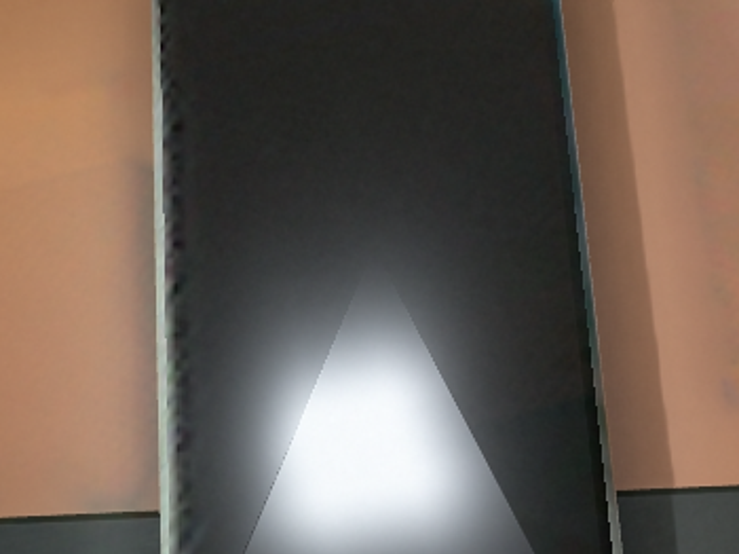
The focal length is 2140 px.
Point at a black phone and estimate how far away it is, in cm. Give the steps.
Position in the image: (431, 506)
Opposite edges: (158, 377), (601, 369)
Size in pixels = sqrt((601 - 158)^2 + (377 - 369)^2) = 443 px
Physical size ≈ 6.9 cm
Depth = focal length * physical size / size in pixels = 2140 * 6.9 / 443 = 33.3 cm
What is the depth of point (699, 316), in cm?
35.8
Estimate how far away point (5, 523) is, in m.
0.328
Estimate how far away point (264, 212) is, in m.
0.350
